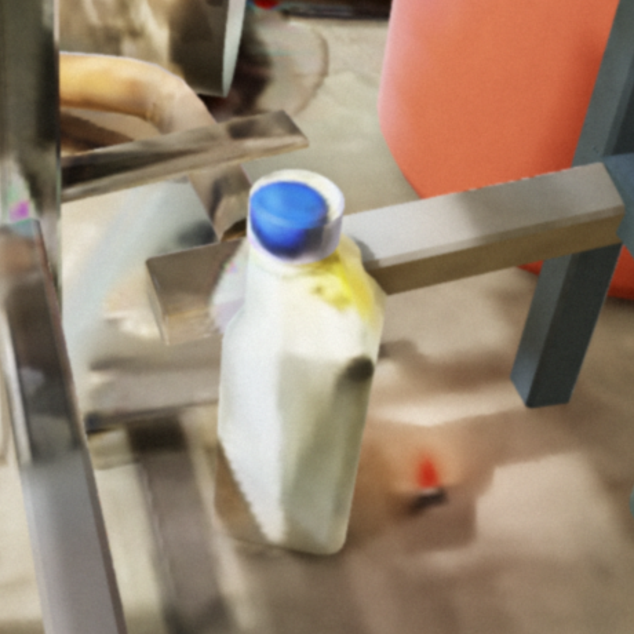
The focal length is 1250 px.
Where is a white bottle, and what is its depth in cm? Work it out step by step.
Position in the image: (301, 408)
Edge pixels: (222, 346), (374, 373)
Apparent size = √((374 − 222)² + (373 − 346)²) = 154 px
Actual size ≈ 6.5 cm
Depth = focal length × actual size / apparent size = 1250 × 6.5 / 154 = 52.8 cm
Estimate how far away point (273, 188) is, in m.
0.502
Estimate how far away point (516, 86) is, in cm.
69.4
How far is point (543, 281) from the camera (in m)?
0.651
